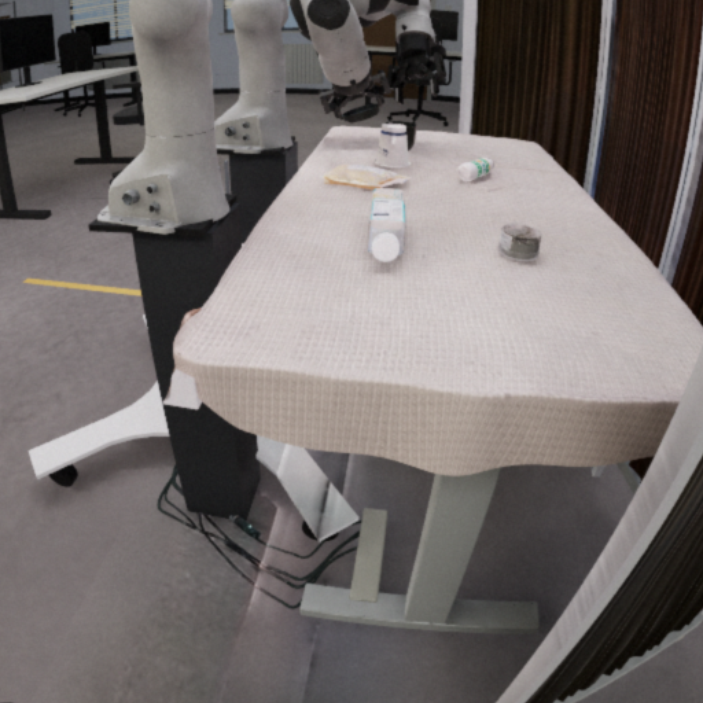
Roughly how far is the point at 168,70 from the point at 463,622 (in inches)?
42.14

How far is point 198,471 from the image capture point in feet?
3.579

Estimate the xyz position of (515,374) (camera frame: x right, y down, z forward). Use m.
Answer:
(0.159, 0.024, 0.509)

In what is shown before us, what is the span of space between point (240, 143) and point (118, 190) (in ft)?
1.627

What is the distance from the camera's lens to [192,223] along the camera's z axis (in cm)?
78.3

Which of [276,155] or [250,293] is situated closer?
[250,293]

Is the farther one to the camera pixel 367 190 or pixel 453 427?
pixel 367 190

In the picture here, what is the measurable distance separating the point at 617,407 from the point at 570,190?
0.714 m

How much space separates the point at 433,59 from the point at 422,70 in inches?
1.47

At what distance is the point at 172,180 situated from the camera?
28.99 inches

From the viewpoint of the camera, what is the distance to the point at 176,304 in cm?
86.0

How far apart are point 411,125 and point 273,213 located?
57.5 centimetres

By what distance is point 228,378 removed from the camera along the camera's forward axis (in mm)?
514

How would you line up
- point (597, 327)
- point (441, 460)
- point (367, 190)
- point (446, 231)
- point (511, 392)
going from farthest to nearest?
point (367, 190) → point (446, 231) → point (597, 327) → point (441, 460) → point (511, 392)

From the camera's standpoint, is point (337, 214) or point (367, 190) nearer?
point (337, 214)

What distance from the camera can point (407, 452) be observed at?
1.774ft

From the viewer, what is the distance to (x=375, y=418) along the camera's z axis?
0.523 m

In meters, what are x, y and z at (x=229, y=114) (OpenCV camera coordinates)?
(-0.285, -0.557, 1.168)

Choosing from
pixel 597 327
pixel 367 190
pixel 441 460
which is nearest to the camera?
pixel 441 460

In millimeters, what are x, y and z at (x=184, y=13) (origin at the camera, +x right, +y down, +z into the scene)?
(-208, -424, 565)

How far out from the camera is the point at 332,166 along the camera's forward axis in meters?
1.094

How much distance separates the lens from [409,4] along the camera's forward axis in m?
1.063

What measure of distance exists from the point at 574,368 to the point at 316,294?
30.1 cm
